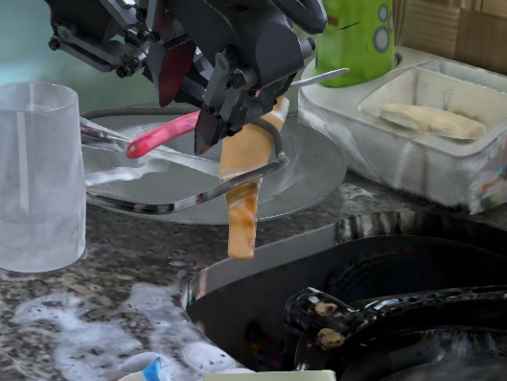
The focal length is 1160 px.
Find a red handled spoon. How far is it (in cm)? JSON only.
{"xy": [135, 147], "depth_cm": 59.4}
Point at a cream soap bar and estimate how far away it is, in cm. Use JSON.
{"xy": [447, 121], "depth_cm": 91.1}
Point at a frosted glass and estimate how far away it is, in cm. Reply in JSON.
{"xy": [45, 125], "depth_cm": 72.7}
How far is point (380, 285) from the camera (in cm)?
90.5
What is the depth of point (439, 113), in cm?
93.3
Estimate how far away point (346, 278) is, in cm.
88.9
